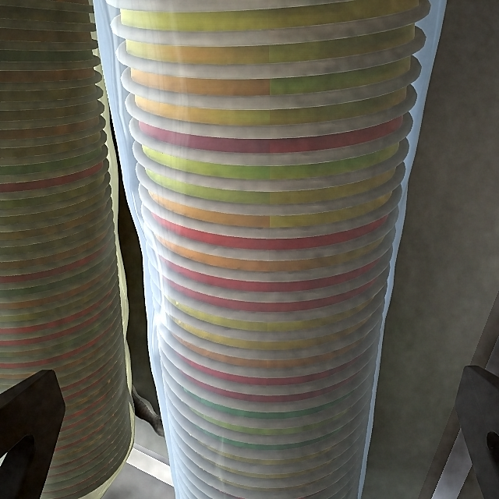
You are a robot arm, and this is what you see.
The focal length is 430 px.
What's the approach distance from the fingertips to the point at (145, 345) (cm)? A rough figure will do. 15 cm more.
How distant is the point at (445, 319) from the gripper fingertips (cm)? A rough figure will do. Around 12 cm to the point at (445, 319).
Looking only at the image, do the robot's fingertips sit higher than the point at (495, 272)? No.
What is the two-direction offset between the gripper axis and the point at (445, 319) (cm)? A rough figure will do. The in-plane displacement from the gripper axis to the point at (445, 319) amounts to 9 cm right and 4 cm down.
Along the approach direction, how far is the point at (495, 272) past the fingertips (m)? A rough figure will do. About 0.07 m along the axis.
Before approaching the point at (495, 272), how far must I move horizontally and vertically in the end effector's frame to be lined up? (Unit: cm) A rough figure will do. In gripper coordinates, pointing the fingers straight at the point at (495, 272) calls for a shift of 10 cm right and 1 cm down.
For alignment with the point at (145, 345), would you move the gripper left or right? Looks like left.
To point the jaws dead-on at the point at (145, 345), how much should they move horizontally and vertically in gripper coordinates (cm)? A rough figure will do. To center the point at (145, 345) on the tool axis, the gripper moves 7 cm left and 11 cm down.
